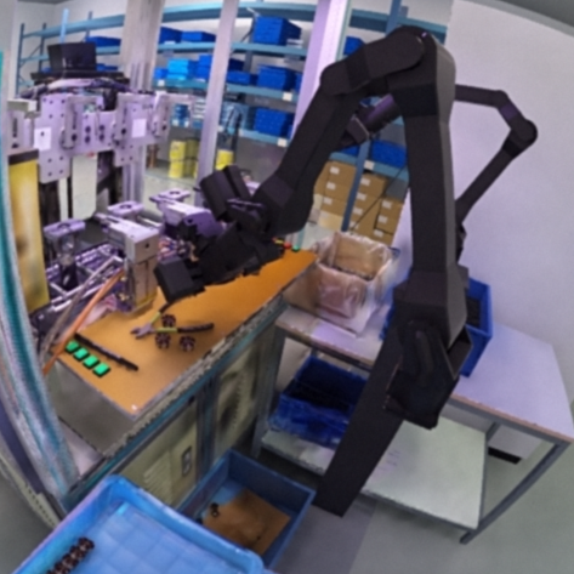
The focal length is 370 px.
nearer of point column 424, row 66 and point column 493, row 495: point column 424, row 66
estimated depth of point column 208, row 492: 117.5 cm
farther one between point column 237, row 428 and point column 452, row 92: point column 237, row 428
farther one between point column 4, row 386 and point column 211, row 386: point column 211, row 386
